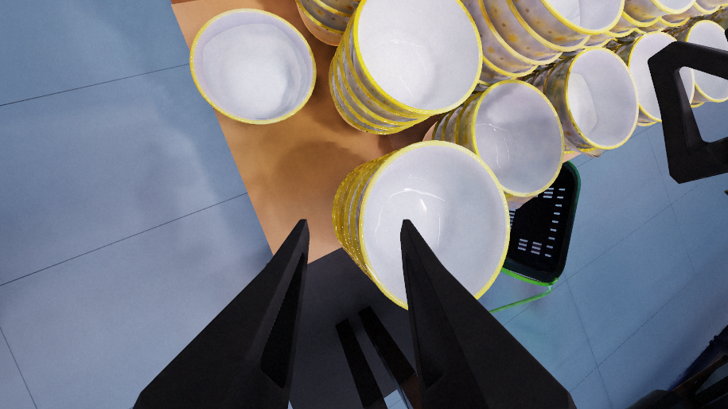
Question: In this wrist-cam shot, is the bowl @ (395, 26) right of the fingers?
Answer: Yep

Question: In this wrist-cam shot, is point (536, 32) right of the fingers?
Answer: Yep

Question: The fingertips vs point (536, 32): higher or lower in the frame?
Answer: Lower

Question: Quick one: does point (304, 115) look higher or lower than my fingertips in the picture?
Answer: Higher

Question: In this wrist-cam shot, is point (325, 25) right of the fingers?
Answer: Nope

